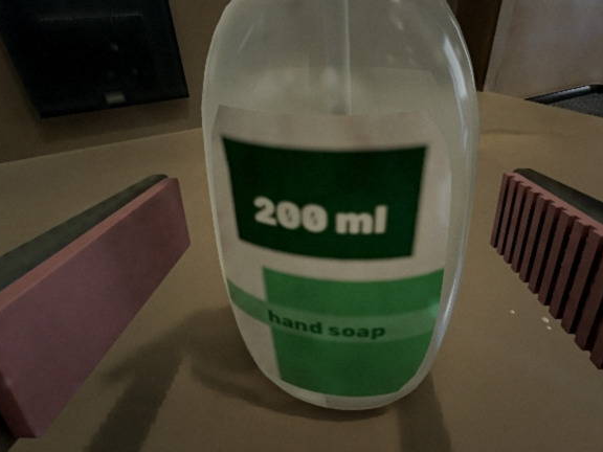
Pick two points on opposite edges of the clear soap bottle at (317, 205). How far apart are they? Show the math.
Real span ≈ 5.9 cm
Opposite edges: (211, 205), (473, 205)
Span in pixels = 473 − 211 = 262 px
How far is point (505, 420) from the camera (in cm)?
11.3
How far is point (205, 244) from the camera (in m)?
0.197
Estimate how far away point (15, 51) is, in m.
0.271
